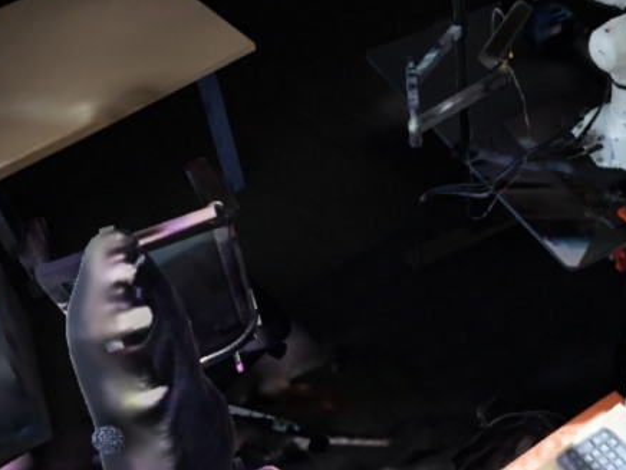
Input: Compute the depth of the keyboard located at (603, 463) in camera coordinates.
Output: 154 cm
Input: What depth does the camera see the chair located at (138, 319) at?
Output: 166 cm
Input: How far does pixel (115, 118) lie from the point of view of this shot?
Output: 280 cm
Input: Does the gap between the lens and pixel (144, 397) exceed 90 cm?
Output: yep
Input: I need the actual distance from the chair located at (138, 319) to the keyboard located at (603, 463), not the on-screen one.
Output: 87 cm
